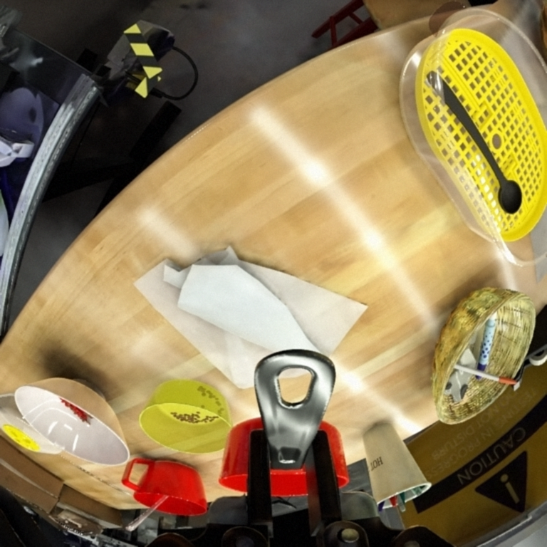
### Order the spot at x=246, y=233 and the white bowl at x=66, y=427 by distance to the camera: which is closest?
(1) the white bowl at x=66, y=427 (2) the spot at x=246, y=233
2

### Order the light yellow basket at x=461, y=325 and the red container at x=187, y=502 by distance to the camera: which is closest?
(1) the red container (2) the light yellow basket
2

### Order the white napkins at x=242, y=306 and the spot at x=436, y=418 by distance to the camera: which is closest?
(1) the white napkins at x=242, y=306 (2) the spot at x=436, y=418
1

